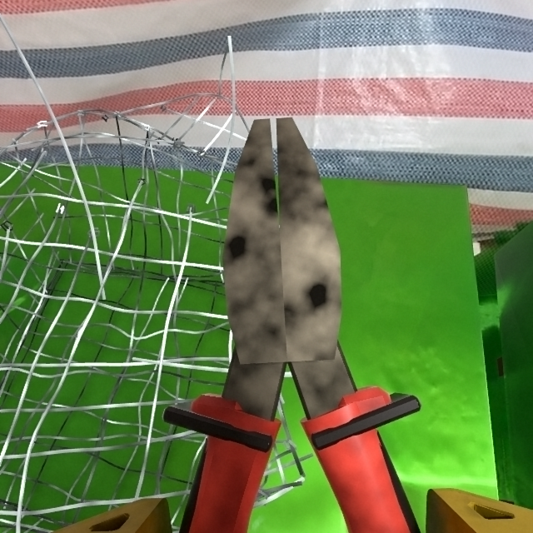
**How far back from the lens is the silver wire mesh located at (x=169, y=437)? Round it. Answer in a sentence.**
The depth of the silver wire mesh located at (x=169, y=437) is 22 cm.

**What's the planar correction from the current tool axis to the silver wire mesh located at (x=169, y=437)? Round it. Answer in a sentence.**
Aligning the claw with the silver wire mesh located at (x=169, y=437) in the gripper frame takes 6 cm left and 7 cm down.

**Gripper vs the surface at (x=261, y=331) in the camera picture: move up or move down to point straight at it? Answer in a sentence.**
To point right at the surface at (x=261, y=331), the image-frame shift for the gripper is up.

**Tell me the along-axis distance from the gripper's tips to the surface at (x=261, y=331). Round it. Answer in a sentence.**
Ignoring sideways offset, the surface at (x=261, y=331) is ahead of the fingertips along the gripper's pointing direction by 1 cm.

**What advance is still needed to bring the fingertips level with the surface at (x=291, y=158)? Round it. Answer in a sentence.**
The surface at (x=291, y=158) lies ahead of the gripper tips, along the gripper axis, by 3 cm.

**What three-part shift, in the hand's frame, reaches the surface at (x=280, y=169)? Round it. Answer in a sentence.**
I can touch the surface at (x=280, y=169) with my fingertips by moving 0 cm left, 7 cm up and 3 cm forward.

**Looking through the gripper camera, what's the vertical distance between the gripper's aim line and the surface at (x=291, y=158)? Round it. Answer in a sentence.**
In the eye-in-hand camera, the up/down gap between the gripper's aim and the surface at (x=291, y=158) is 7 cm up.

